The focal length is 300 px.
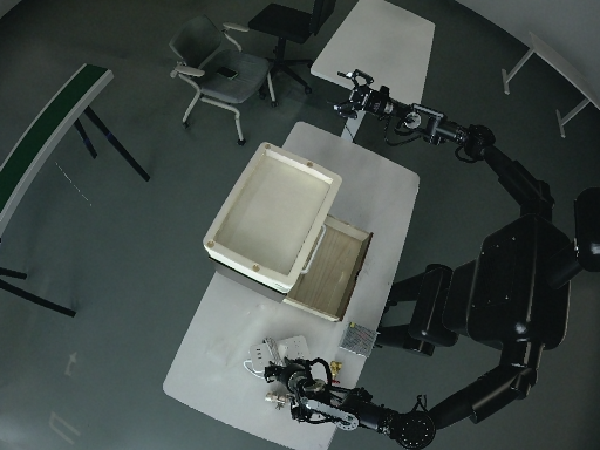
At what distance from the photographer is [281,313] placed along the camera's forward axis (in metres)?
0.993

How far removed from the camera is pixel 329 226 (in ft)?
3.639

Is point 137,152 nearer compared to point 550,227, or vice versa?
point 550,227

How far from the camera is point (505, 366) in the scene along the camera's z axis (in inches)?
19.64

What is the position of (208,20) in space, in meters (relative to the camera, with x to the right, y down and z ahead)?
(-0.548, -1.217, 1.470)

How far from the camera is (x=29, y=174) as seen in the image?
104.0 cm

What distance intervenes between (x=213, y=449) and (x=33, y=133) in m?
1.994

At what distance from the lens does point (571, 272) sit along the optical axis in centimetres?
44.5

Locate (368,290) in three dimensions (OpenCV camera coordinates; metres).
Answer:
(0.247, 0.235, 1.062)

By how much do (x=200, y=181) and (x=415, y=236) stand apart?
4.928 feet

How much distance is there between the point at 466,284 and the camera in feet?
2.548

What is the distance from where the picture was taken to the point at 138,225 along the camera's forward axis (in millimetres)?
1760

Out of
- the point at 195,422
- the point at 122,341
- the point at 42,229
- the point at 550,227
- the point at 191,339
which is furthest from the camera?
the point at 42,229

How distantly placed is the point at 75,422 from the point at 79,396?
192mm

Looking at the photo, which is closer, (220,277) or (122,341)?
(220,277)

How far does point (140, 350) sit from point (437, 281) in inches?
63.17

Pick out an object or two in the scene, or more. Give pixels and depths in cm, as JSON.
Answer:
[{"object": "silver metal valve", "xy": [281, 399], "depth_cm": 85.9}, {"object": "chair", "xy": [197, 29], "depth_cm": 144.4}, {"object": "cream box", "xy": [272, 236], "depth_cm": 78.1}, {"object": "silver metal power supply", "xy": [358, 339], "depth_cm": 95.3}, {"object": "cabinet", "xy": [322, 287], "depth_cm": 102.7}]

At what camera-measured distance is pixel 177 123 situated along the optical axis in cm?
205.9
